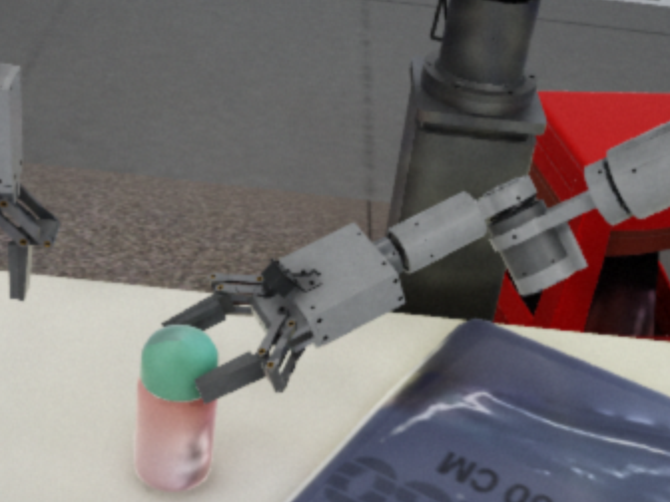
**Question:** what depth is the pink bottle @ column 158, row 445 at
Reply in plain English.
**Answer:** 108 cm, roughly.

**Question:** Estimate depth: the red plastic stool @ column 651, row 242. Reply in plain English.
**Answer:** 226 cm or so.

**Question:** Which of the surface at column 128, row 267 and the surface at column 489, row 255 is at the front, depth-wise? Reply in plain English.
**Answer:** The surface at column 489, row 255 is closer.

